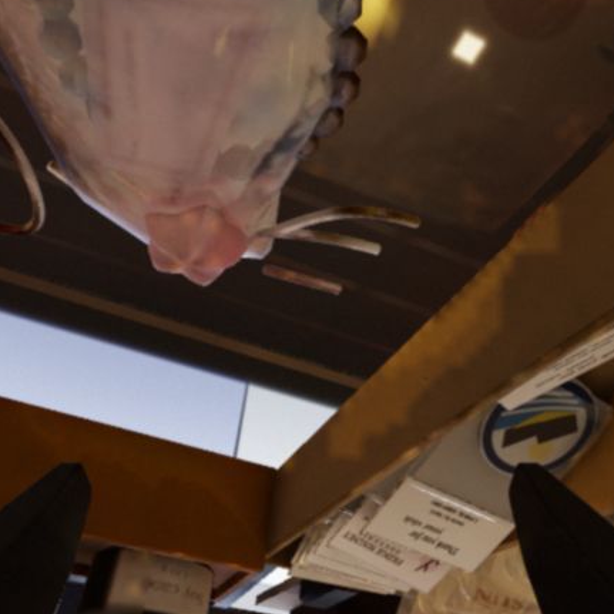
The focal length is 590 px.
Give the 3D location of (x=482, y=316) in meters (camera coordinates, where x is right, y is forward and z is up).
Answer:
(0.054, 0.180, -0.003)

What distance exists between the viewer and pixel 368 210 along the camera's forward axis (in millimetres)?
163

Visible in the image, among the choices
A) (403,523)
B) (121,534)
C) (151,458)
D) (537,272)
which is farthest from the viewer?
(151,458)

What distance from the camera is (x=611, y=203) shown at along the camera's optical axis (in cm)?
14.5

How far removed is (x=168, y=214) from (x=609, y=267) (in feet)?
0.361

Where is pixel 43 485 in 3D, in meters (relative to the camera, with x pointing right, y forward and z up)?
(-0.048, 0.108, -0.033)

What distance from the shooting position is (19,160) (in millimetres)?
166

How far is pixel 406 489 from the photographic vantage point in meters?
0.233

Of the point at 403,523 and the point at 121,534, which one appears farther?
the point at 121,534

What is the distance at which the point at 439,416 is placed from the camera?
0.183 m

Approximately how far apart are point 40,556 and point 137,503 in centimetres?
18.7

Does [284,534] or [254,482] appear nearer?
[284,534]

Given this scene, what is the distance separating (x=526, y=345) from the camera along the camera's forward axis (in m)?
0.155

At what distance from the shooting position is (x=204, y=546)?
27.8 cm

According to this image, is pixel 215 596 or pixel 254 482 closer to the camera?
pixel 254 482

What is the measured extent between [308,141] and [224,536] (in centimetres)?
20.8

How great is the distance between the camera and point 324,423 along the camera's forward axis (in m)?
0.274

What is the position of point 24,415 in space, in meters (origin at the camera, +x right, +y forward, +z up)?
(-0.134, 0.280, -0.052)

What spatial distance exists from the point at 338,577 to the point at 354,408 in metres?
0.115

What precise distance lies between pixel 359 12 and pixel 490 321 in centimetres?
9.2

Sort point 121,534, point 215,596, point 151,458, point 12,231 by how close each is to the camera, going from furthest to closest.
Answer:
point 215,596 > point 151,458 > point 121,534 > point 12,231

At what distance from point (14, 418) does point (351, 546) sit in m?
0.167

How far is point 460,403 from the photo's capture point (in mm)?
174
